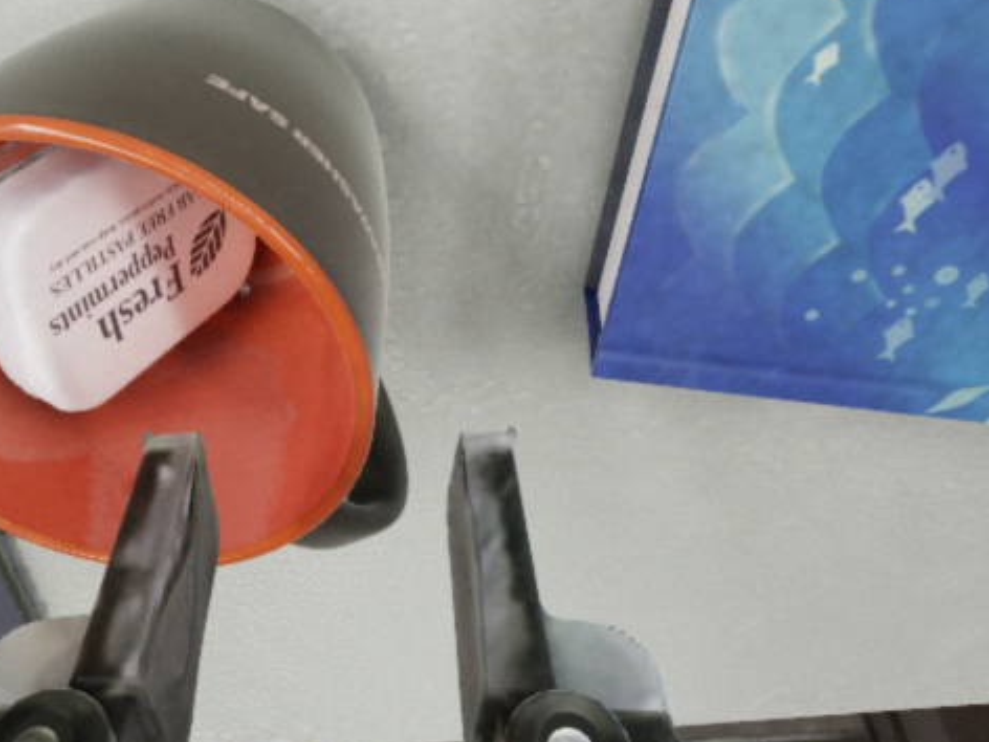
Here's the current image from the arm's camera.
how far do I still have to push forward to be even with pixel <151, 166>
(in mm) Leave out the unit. 17
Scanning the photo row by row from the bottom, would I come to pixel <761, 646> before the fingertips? yes
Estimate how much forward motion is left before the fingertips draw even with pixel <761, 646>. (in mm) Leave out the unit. 86
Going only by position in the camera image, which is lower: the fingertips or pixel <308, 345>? the fingertips
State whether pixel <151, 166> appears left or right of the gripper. left
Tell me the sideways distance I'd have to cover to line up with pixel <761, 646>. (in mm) right: 133
